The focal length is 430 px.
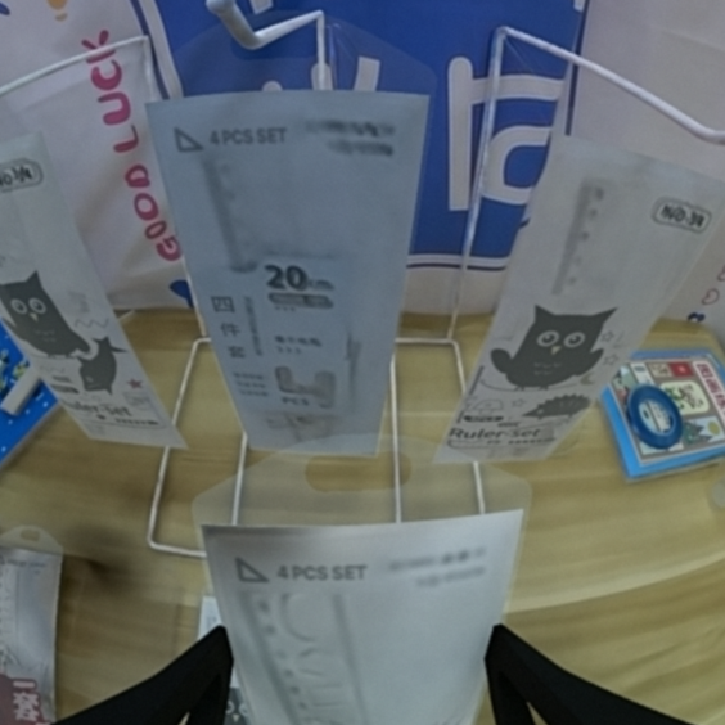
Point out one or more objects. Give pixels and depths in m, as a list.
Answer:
- colourful book (705, 395): 0.363 m
- white ruler set packet (67, 305): 0.155 m
- white wire rack (607, 75): 0.111 m

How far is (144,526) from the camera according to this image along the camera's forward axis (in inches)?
11.10

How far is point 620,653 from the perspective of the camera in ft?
0.74

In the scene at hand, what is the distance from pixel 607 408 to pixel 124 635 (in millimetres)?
446

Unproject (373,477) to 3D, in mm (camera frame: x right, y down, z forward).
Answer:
(9, 88, 319)

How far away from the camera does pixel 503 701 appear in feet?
0.28

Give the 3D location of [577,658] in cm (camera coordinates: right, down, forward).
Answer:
(15.6, 21.3, 22.7)

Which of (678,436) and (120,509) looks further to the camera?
(678,436)

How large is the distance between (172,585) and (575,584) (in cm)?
29.6

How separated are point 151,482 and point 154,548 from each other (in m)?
0.06

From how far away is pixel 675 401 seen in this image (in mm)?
358

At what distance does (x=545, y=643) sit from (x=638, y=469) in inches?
6.75

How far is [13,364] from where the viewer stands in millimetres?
356

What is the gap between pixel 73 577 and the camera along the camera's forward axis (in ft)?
0.81

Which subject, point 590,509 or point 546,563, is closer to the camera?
point 546,563

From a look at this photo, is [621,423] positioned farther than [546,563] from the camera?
Yes

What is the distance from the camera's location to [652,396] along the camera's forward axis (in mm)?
356

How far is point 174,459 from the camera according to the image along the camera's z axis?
1.046 feet
